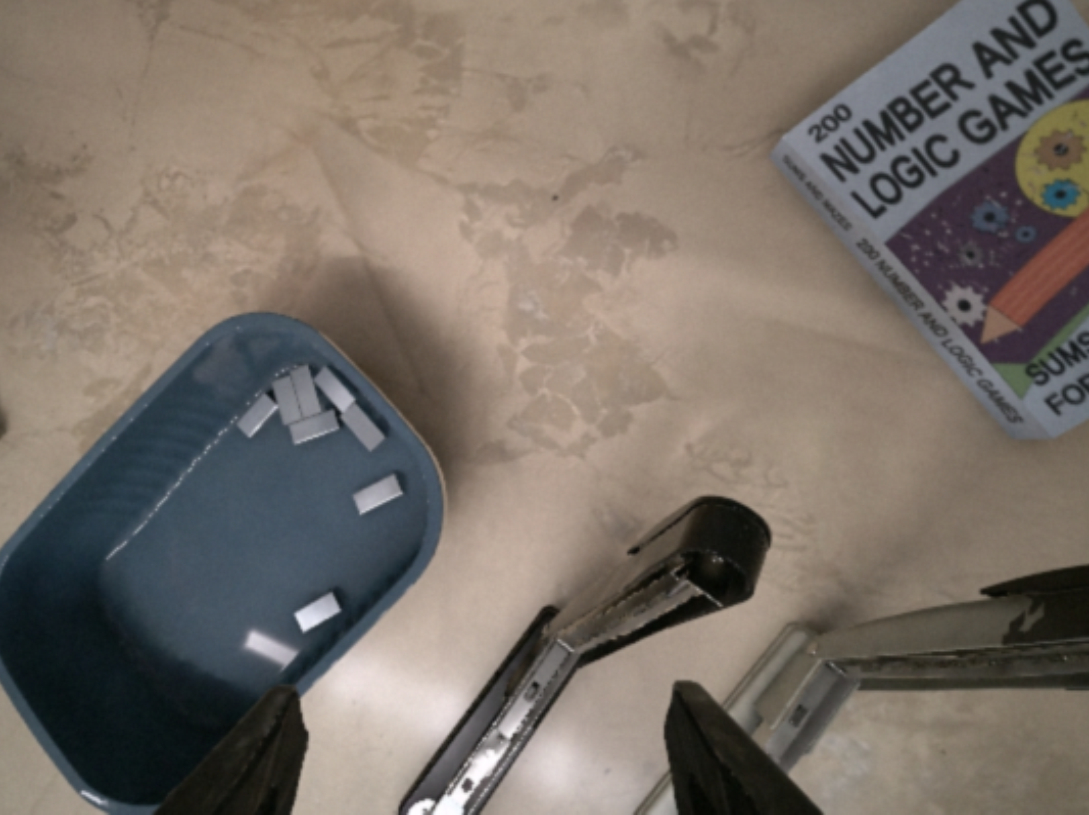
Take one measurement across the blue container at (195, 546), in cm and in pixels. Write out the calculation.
Actual size ≈ 16.6 cm
Edge pixels: (88, 450), (318, 680)
Size in pixels = √((318 − 88)² + (680 − 450)²) = 325 px
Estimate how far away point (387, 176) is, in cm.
33.3
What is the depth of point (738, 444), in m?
0.288
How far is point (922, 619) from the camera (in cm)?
20.9
